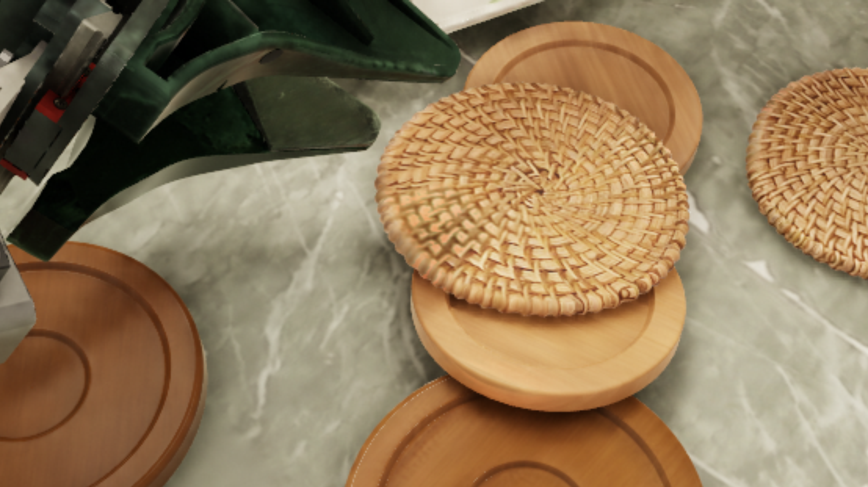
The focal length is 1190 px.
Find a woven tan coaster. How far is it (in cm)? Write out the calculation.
Position in the image: (613, 201)
Edges: (374, 198), (687, 198)
Apparent size = 687 - 374 = 313 px
Physical size ≈ 10.9 cm
Distance from the camera = focal length * physical size / apparent size = 1190 * 10.9 / 313 = 41.4 cm
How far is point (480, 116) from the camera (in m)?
0.433
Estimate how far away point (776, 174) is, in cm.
43.7
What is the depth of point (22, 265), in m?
0.397
